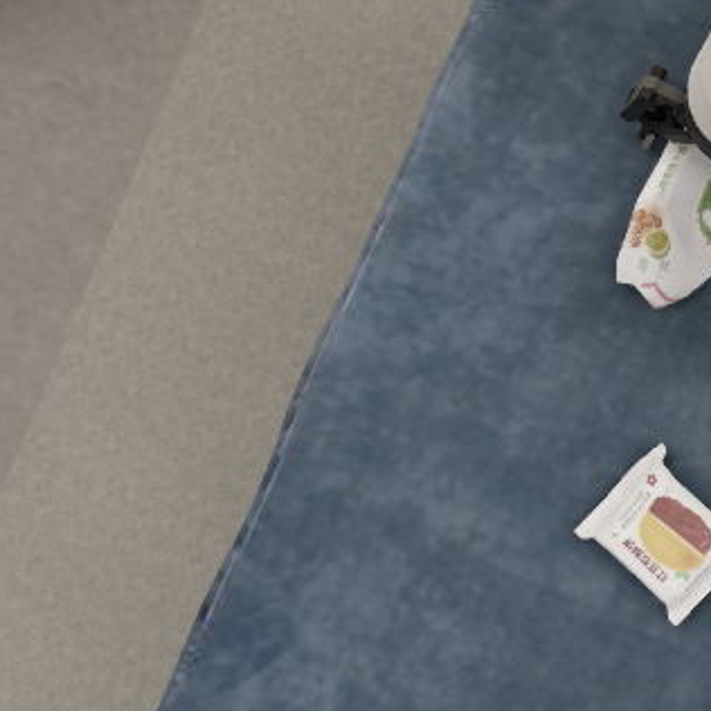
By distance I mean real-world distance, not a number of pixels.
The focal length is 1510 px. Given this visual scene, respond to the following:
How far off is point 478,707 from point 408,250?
1.102 ft

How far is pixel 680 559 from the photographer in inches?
41.93

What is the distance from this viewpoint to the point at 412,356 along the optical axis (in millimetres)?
1117

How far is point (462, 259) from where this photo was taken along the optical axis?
44.32 inches

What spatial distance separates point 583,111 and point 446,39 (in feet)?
2.739

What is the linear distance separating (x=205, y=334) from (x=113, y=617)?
36.4 centimetres

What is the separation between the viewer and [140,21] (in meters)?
1.962

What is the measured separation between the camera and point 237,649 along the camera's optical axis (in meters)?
1.092

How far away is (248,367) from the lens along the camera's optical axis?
1.891 metres

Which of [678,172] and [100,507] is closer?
[678,172]

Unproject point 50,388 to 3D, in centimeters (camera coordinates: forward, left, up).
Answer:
(189.8, 37.9, -4.0)

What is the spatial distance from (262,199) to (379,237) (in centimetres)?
80.9

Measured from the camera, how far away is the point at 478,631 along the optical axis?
1087 millimetres

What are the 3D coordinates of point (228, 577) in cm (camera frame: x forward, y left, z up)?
(110.0, 9.2, -16.0)

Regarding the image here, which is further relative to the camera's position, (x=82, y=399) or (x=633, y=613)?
(x=82, y=399)

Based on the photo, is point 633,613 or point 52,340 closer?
point 633,613

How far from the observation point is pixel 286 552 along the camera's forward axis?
110.1 cm
